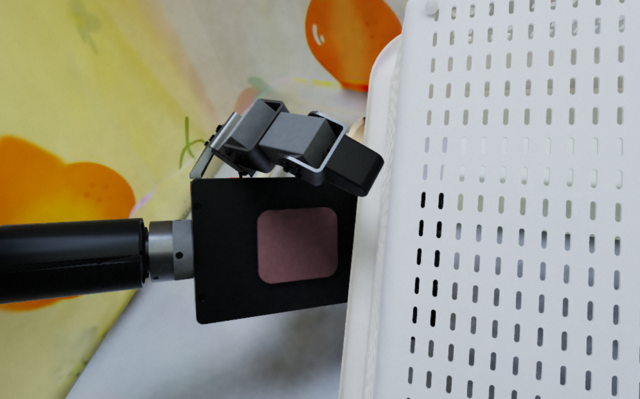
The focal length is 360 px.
Question: What's the z-distance of the white basket near [391, 253] from the camera?
(A) 16 cm
(B) 9 cm
(C) 27 cm
Answer: (A)

Question: what is distance between the white basket near [391, 253] and the point at [454, 87]
(A) 20 cm
(B) 12 cm
(C) 8 cm
Answer: (C)

Question: What is the depth value of the point at [403, 47]?
(A) 17 cm
(B) 36 cm
Answer: (A)

Question: Is the point at [597, 332] out past 5.8 cm from the camera?
(A) Yes
(B) No
Answer: (A)

Question: Estimate the camera's range to the point at [358, 231].
(A) 27 cm
(B) 15 cm
(C) 8 cm
(D) 5 cm
Answer: (A)

Question: Report the depth value at the point at [447, 332].
(A) 26 cm
(B) 8 cm
(C) 14 cm
(D) 4 cm
Answer: (C)

Question: From where the camera sits, does the point at [454, 87] lie nearer than the point at [20, 173]?
(A) Yes
(B) No
Answer: (A)

Question: is the camera less than 30 cm away from the point at [405, 151]
(A) No
(B) Yes
Answer: (B)

